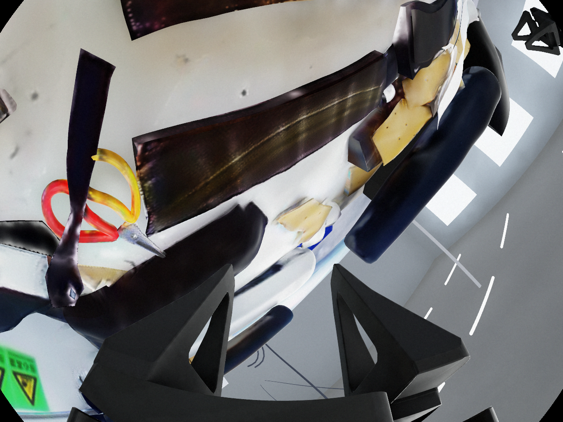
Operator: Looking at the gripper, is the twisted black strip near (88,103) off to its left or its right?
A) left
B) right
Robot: A
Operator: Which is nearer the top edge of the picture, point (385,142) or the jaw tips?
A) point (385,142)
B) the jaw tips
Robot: A
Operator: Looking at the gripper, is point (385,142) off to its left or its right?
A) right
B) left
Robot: A
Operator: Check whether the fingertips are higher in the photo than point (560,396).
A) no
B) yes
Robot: B
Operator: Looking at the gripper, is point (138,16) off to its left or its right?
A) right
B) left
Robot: B
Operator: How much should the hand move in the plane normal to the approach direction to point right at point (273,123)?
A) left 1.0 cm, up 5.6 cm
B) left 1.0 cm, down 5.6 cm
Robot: A
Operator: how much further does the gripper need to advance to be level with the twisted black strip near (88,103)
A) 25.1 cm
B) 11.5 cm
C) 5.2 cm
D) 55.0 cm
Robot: C
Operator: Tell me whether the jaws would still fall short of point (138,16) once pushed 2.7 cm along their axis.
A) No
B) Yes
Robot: B
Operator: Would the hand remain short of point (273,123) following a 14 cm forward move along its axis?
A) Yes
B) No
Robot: A
